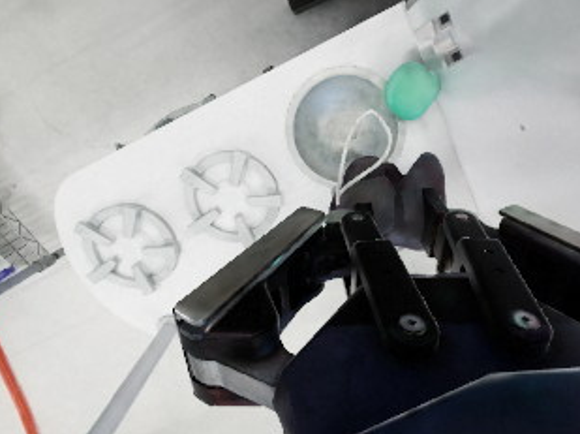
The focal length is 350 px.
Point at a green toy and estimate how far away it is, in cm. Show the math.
Location: (402, 100)
Opposite edges: (390, 75), (429, 105)
Size in the image = sqrt((429 - 390)^2 + (105 - 75)^2) = 49 px
Real size ≈ 5.8 cm
Distance = focal length * real size / size in the image = 350 * 5.8 / 49 = 41.4 cm
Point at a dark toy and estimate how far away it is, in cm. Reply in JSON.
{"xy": [359, 179], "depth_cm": 14.4}
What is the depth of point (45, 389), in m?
1.141
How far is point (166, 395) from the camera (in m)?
1.166
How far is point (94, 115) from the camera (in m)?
0.877
